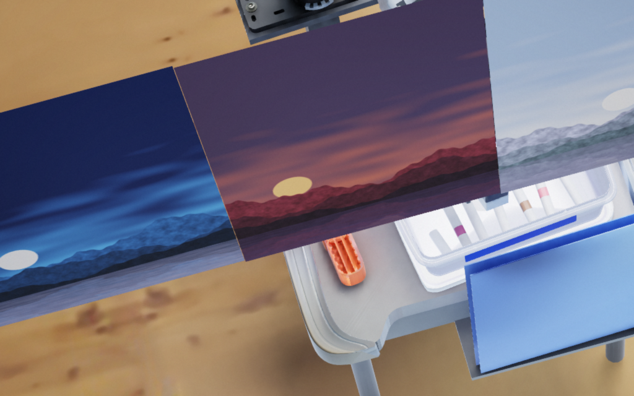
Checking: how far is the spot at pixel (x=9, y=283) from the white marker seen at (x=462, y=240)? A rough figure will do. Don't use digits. Sixty-eight centimetres.
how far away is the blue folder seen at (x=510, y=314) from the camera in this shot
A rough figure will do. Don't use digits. Two hundred twenty-nine centimetres.
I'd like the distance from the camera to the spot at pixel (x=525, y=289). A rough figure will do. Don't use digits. Two hundred twenty-four centimetres.
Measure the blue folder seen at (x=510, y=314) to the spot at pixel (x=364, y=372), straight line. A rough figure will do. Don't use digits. Thirty-nine centimetres.
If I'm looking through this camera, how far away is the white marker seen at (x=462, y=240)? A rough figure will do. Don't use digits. Two hundred forty centimetres.
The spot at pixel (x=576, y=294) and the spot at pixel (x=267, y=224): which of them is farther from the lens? The spot at pixel (x=576, y=294).
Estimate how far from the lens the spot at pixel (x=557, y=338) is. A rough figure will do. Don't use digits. Two hundred forty centimetres.
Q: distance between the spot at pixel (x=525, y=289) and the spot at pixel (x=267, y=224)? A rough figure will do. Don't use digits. Forty-two centimetres.
